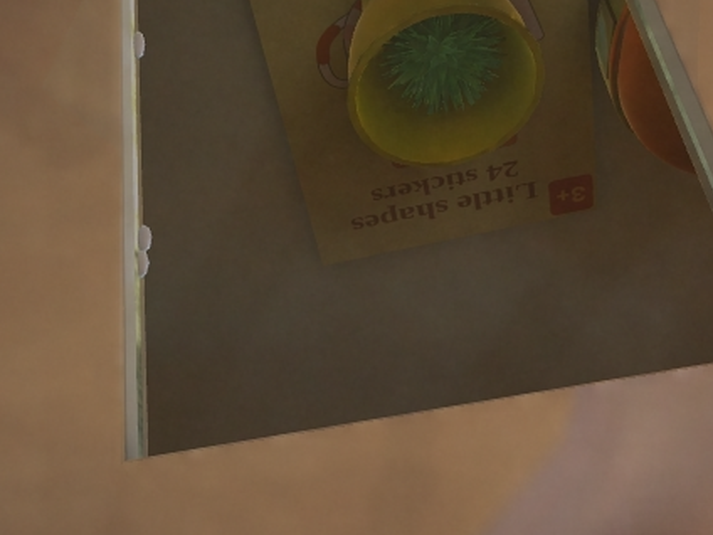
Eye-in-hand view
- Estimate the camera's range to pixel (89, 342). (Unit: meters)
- About 0.225 meters from the camera.
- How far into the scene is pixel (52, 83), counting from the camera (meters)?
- Close to 0.270 meters.
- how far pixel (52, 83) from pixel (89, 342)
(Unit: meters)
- roughly 0.068 meters
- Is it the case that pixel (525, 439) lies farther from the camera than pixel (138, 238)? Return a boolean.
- false
